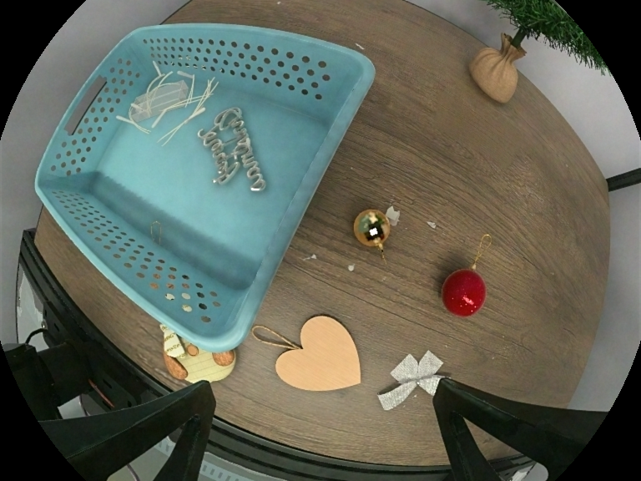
What distance separates the clear rectangular box seen at x=170, y=102 from the camera?
1: 33.6 cm
2: 18.6 cm
3: 10.3 cm
Answer:
2
What distance separates the small gold ball ornament seen at x=370, y=223 from the white lettering ornament seen at x=222, y=169?
1: 9.2 cm
2: 14.0 cm
Answer:
2
What's the distance to the light blue plastic basket seen at x=217, y=225 from the camera position?
1: 120.0 cm
2: 19.3 cm
3: 35.5 cm
4: 65.2 cm
Answer:
2
Depth of the spot at x=452, y=15 from the viewer?
1: 25.1 cm
2: 9.7 cm
3: 15.6 cm
4: 6.0 cm
Answer:
1
How far from the red ball ornament seen at x=466, y=282 is the white bow ornament seen at x=430, y=381?
1: 10.9 cm
2: 18.4 cm
Answer:
1
Distance to the white lettering ornament seen at x=222, y=169 exceeds distance to the red ball ornament seen at x=466, y=282 by how much?
1: 2.9 cm
2: 4.5 cm
Answer:
1
